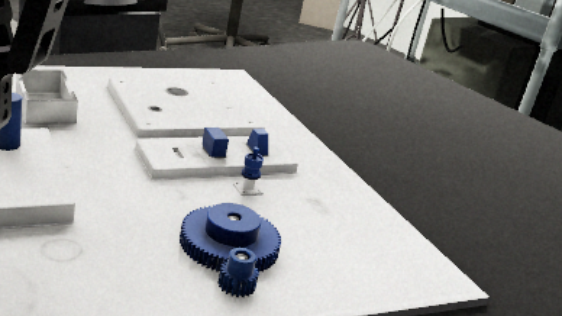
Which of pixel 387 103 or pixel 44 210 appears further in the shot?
pixel 387 103

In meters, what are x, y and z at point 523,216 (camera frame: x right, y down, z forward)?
(0.188, 0.046, 0.559)

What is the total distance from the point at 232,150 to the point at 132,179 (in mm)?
88

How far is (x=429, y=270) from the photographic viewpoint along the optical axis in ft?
1.468

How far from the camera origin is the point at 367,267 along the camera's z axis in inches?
17.14

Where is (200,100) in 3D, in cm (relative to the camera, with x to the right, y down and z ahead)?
(-7.2, -5.1, 60.7)

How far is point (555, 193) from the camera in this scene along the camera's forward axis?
612mm

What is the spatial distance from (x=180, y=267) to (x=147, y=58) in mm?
380

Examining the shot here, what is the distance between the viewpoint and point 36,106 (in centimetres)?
51.4

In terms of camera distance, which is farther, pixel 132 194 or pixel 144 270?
pixel 132 194

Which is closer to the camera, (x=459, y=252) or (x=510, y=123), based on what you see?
(x=459, y=252)

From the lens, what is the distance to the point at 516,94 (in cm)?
174.2

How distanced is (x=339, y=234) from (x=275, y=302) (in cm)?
9.5

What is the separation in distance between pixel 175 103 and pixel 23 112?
13.0 centimetres

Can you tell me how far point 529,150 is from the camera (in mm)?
695

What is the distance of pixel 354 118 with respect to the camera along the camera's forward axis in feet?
2.236

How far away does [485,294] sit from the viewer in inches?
17.15
